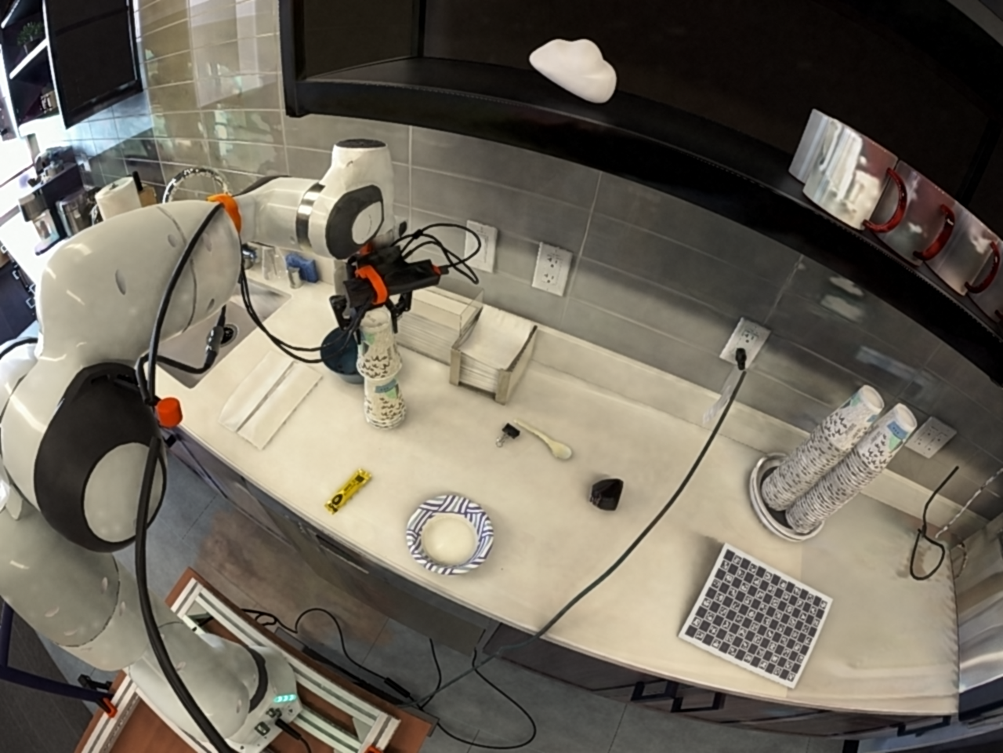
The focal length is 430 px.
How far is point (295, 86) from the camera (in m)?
0.45
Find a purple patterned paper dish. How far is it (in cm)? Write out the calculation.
Pixel: (436, 535)
Endpoints: (406, 535), (493, 535)
Size in the image = 493 - 406 = 87 px
True size: about 15.0 cm
Depth = focal length * true size / size in the image = 430 * 15.0 / 87 = 74.1 cm
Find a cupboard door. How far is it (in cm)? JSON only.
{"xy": [837, 725], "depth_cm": 76.3}
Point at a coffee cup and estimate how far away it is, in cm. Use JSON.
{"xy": [373, 365], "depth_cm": 75.4}
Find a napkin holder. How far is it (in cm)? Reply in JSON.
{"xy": [501, 391], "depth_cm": 93.6}
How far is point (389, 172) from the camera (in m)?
0.52
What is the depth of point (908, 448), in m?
0.74
